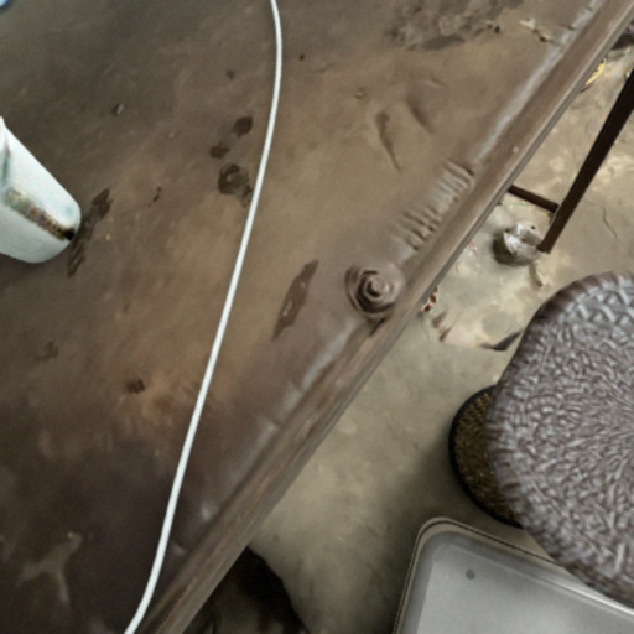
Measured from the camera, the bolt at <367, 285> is 14.3 cm away.
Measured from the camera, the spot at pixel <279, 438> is 13.8 cm away.
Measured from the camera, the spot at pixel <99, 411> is 15.5 cm away.
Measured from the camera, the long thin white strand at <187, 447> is 14.0 cm away.
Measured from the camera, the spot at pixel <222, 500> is 13.4 cm away.
